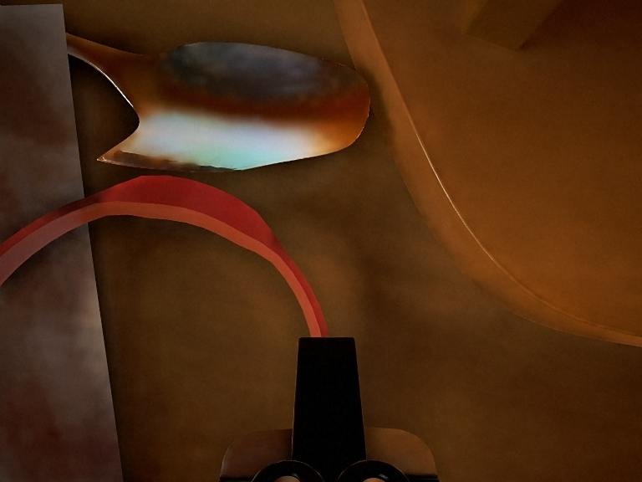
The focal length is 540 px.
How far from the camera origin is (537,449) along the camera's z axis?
0.159m

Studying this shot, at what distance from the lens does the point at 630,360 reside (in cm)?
17.0

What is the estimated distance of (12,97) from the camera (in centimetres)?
13.9

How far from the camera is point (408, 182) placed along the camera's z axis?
0.545ft

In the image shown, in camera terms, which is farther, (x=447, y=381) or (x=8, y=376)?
(x=447, y=381)

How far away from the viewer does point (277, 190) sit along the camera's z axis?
161 mm

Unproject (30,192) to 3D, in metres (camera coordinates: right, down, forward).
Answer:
(-0.074, -0.012, 0.137)

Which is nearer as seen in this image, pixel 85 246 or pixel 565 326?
pixel 85 246

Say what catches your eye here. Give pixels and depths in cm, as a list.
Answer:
- red wristband (145, 192): 11.5 cm
- metal spoon (262, 106): 16.2 cm

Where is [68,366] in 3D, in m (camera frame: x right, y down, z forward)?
(-0.063, 0.031, 0.134)

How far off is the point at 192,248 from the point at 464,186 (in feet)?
0.257

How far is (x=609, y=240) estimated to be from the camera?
6.05 inches

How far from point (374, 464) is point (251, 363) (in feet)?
0.232

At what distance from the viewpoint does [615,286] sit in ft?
0.494

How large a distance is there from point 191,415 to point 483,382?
8.4 centimetres

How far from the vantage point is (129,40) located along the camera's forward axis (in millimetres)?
163

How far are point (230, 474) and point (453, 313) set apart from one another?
3.68 inches
